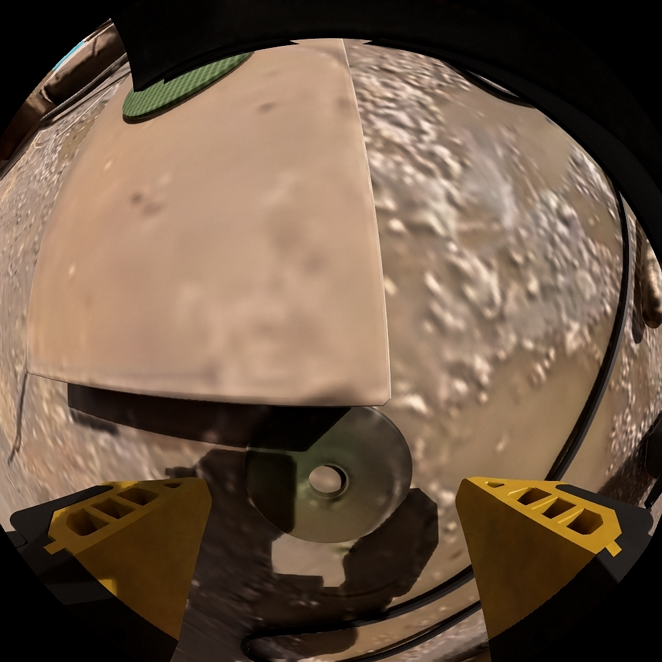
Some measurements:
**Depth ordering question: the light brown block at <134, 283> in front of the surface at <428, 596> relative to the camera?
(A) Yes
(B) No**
(A)

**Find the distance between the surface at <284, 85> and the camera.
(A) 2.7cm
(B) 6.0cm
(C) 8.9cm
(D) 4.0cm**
(B)

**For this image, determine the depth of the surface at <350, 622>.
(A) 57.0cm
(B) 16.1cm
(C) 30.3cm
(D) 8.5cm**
(D)

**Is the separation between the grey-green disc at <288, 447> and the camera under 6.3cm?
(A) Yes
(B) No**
(B)

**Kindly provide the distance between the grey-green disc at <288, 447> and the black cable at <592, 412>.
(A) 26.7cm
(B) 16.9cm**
(B)

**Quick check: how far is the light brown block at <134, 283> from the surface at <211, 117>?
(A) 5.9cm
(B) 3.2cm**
(A)

